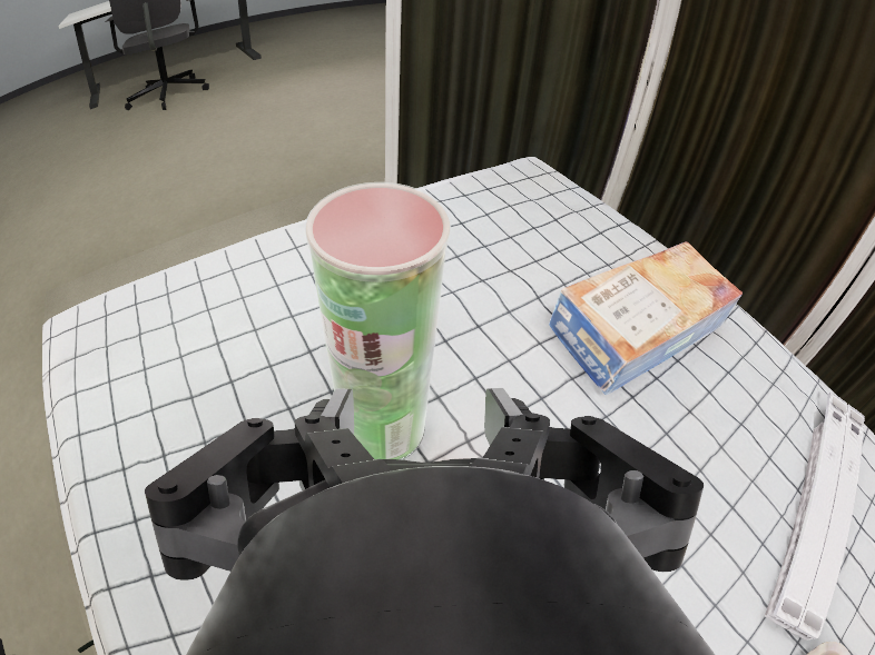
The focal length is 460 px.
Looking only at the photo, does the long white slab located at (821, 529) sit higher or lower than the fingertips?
lower
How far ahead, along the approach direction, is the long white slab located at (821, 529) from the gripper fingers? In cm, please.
4.1 cm
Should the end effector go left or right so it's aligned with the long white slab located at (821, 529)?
right
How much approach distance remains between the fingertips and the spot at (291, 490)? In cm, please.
11.7 cm
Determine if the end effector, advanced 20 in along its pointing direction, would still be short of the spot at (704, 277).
no
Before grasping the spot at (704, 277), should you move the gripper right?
yes
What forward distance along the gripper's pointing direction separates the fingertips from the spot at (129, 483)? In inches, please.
4.0 in
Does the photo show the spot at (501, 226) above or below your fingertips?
above
